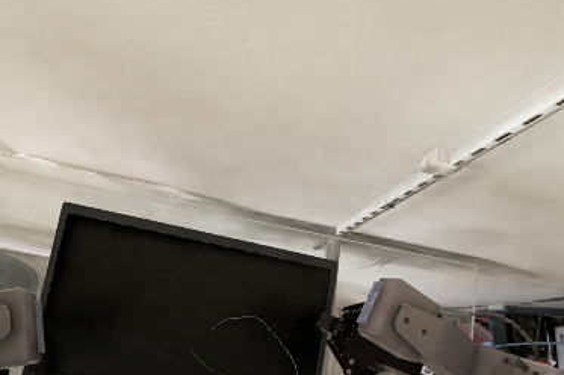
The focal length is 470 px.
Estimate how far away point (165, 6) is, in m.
0.245
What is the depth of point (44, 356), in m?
0.496
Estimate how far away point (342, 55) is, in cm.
26.2
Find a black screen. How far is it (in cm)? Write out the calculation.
Position in the image: (183, 306)
Endpoints: (47, 298), (318, 353)
Span in pixels = sqrt((318 - 47)**2 + (353 - 298)**2) = 277 px
Actual span ~ 32.0 cm
Depth = focal length * actual span / span in pixels = 470 * 32.0 / 277 = 54.3 cm
